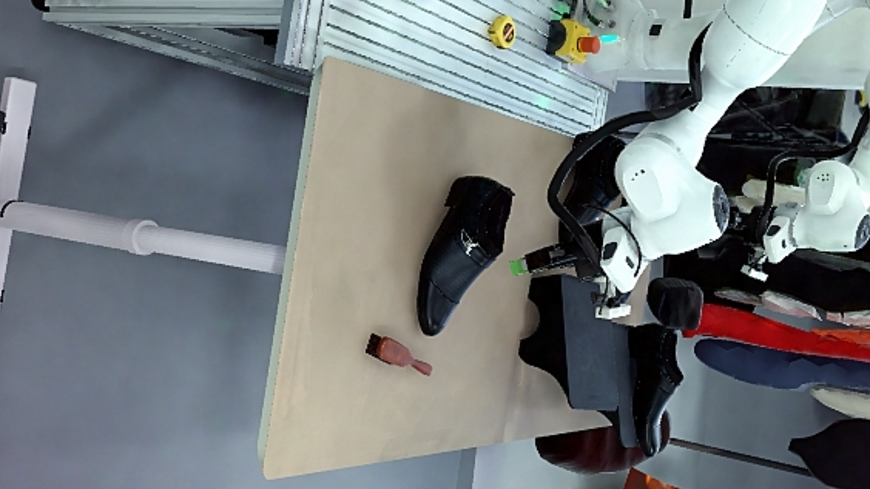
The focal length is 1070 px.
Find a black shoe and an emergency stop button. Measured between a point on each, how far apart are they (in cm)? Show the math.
Black shoe: at (458, 256), depth ≈ 172.2 cm
Emergency stop button: at (574, 40), depth ≈ 224.7 cm
Gap in the image plane ≈ 47.8 cm
Depth gap = 224.7 - 172.2 = 52.5 cm
Straight-line distance = sqrt(gap in the image plane^2 + depth gap^2) = sqrt(47.8^2 + 52.5^2) = 71.0 cm
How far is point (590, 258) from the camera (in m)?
1.578
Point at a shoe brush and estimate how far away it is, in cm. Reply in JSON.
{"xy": [397, 355], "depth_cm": 165.1}
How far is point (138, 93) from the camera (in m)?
2.317
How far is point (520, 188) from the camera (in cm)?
197.5
